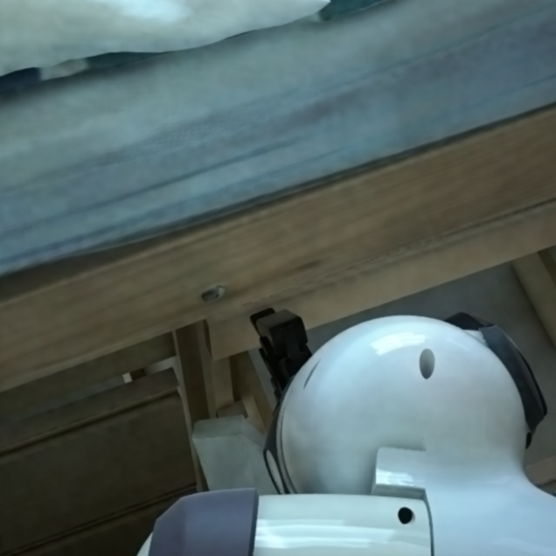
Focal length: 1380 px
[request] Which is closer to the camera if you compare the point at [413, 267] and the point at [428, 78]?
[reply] the point at [428, 78]
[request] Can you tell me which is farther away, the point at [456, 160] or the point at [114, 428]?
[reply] the point at [114, 428]
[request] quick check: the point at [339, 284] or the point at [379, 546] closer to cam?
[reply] the point at [379, 546]
